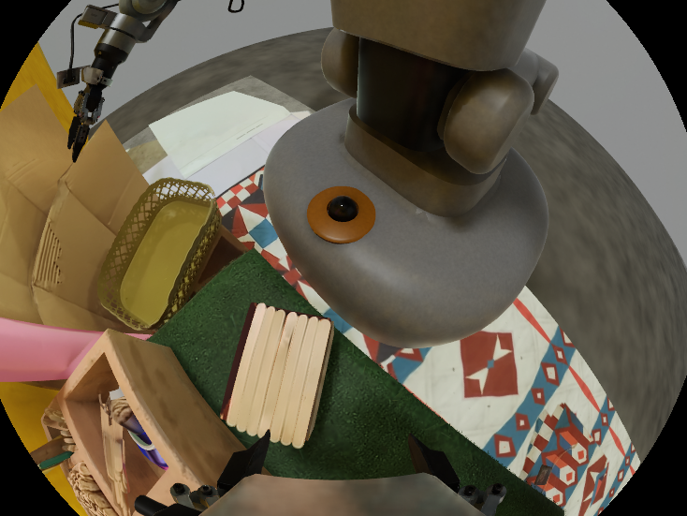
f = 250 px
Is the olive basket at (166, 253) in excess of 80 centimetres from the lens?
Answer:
no
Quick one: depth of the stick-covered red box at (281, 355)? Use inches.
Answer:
approximately 7.5 inches
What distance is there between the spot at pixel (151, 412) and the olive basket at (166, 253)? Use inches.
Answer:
approximately 13.5 inches
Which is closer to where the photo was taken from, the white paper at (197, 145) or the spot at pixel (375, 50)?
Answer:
the spot at pixel (375, 50)
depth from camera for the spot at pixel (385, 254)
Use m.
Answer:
approximately 0.319 metres
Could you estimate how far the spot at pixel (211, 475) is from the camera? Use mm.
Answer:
approximately 126 millimetres
